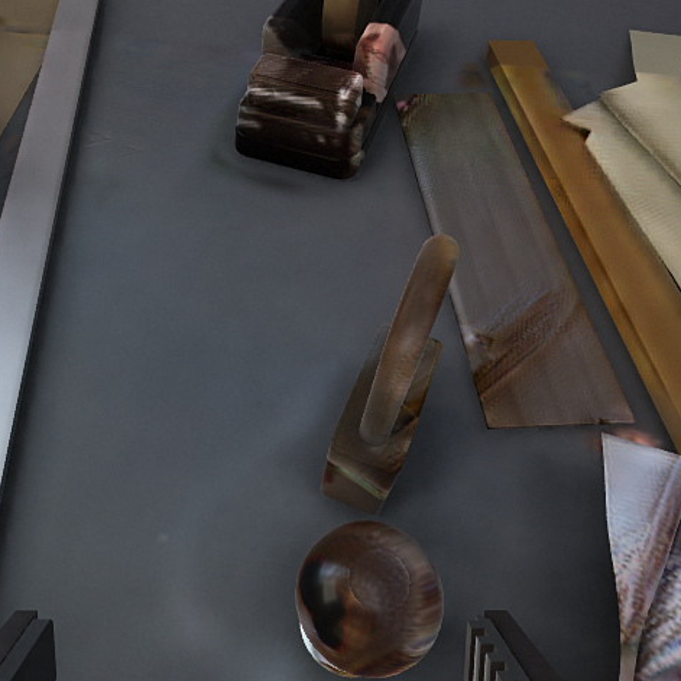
For a straight-on approach to the beige curled material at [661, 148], shift the end effector 7.4 inches to the right and 4.8 inches up.
Relative to the camera, the round brown knob at [366, 609] sits at a depth of 5.0 inches.
Judging by eye, the flat metal blade at [502, 229] is 10.6 inches from the camera.
The round brown knob at [366, 609] is positioned to the gripper's right.
Looking down the gripper's axis, the fingertips are behind the beige curled material by 7.9 inches.
